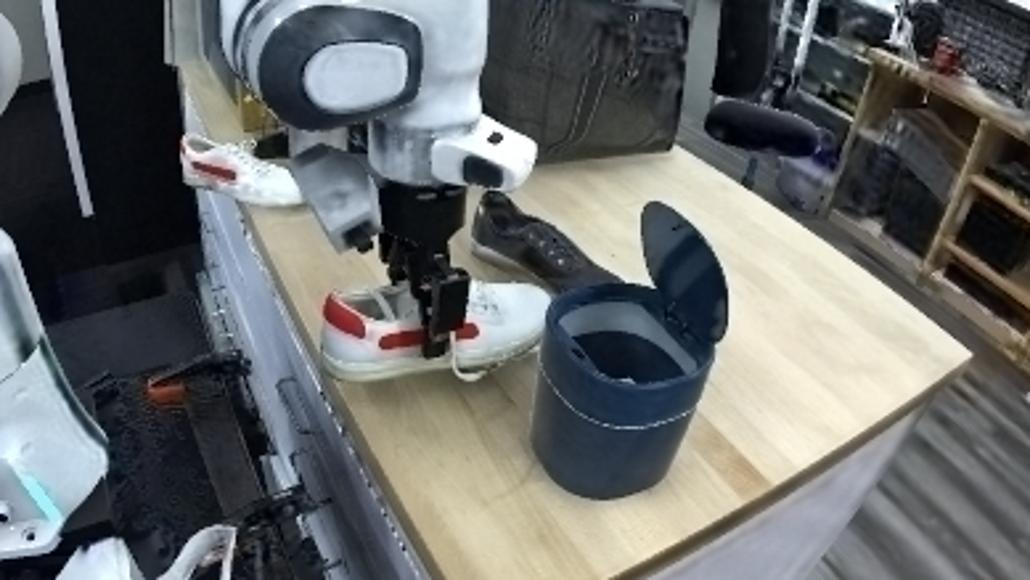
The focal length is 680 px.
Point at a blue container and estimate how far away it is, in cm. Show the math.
Location: (581, 459)
Opposite edges: (529, 416), (672, 464)
Apparent span = sqrt((672 - 529)^2 + (464 - 416)^2) = 151 px
True span ≈ 13.3 cm
Distance = focal length * true span / apparent span = 680 * 13.3 / 151 = 59.9 cm
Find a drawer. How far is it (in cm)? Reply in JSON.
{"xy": [372, 523], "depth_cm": 67.2}
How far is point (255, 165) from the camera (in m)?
0.923
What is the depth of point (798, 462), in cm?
63.3
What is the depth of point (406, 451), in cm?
61.2
